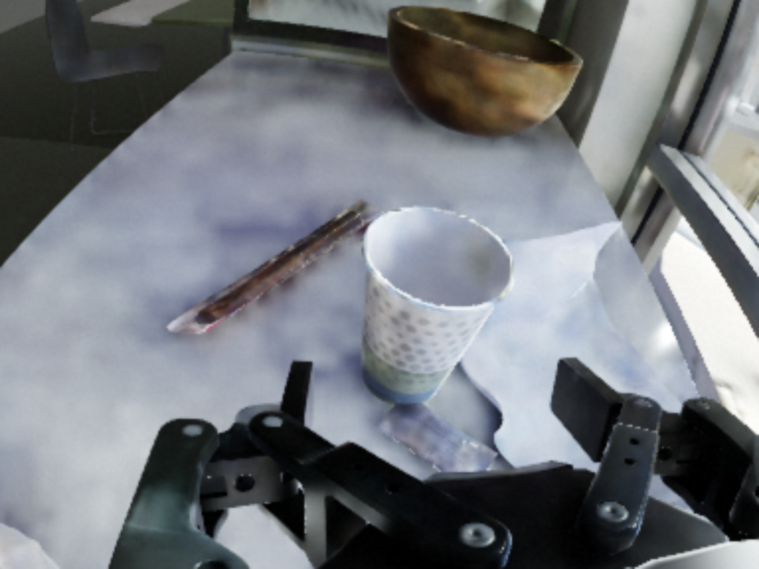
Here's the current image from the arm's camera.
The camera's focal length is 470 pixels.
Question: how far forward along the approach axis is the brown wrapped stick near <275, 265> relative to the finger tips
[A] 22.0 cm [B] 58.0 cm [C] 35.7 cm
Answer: A

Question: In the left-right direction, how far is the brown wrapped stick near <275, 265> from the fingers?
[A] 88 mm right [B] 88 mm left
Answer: B

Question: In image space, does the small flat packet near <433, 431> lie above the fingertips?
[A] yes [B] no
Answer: B

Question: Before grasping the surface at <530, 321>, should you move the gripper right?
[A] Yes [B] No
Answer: A

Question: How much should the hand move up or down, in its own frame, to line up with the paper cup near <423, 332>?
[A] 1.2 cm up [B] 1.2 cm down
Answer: B

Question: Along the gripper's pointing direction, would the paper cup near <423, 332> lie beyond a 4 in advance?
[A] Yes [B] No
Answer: B

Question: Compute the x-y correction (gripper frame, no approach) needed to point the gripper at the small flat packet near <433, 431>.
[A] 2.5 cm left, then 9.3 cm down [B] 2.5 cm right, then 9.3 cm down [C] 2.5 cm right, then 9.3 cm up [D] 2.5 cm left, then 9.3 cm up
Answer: B

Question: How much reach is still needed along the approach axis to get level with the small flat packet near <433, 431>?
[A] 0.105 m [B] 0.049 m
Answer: A

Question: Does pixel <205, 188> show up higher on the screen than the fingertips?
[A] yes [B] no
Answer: A

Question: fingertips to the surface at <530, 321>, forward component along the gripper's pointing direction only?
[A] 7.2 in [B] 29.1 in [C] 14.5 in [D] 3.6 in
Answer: A

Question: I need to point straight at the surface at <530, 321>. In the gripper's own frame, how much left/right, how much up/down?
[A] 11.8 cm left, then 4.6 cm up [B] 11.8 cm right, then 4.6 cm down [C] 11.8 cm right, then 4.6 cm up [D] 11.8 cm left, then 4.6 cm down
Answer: B

